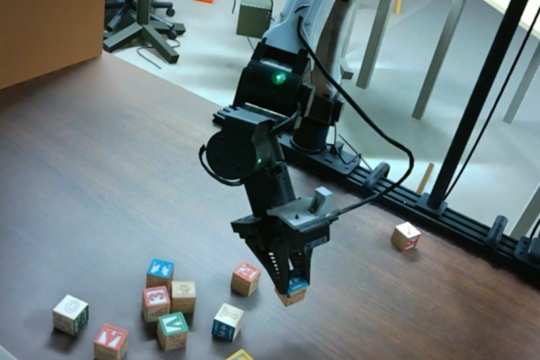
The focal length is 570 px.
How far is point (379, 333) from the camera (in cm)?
75.8
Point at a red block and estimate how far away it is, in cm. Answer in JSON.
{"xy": [155, 298], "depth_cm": 71.0}
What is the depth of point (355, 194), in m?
1.013
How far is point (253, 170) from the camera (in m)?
0.612
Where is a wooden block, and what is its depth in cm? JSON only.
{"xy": [187, 296], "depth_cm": 71.9}
